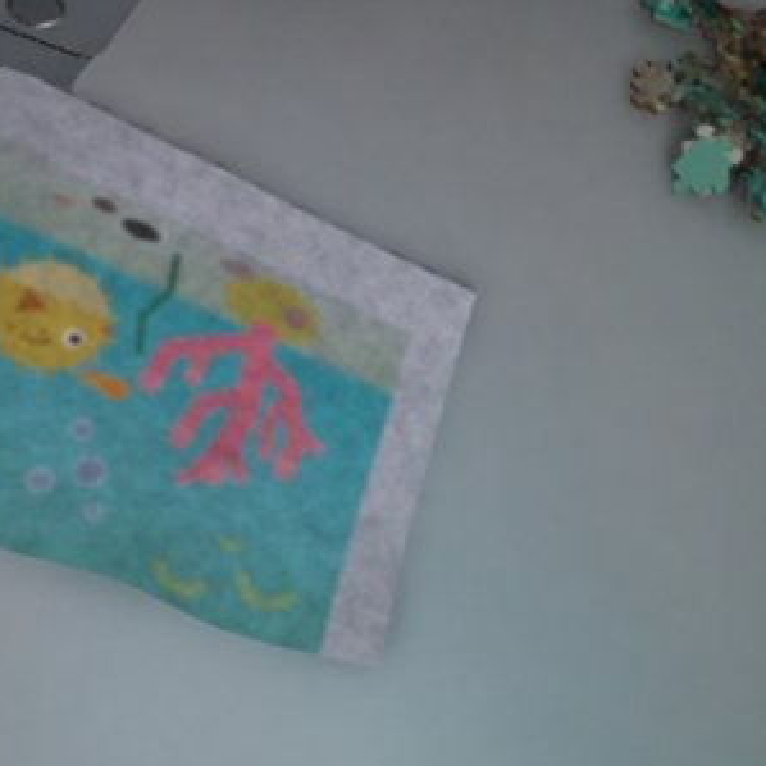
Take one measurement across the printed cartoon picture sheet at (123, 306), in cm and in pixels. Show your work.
Physical size ~ 10.3 cm
Edges: (19, 553), (188, 154)
Apparent size = sqrt((188 - 19)**2 + (553 - 154)**2) = 433 px
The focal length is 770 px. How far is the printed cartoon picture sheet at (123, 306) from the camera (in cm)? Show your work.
Distance = focal length * physical size / apparent size = 770 * 10.3 / 433 = 18.3 cm
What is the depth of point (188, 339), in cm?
18.0
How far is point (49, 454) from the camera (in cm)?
16.3
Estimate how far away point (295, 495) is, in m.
0.178
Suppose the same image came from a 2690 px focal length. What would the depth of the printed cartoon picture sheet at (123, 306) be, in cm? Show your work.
Distance = focal length * physical size / apparent size = 2690 * 10.3 / 433 = 64.0 cm
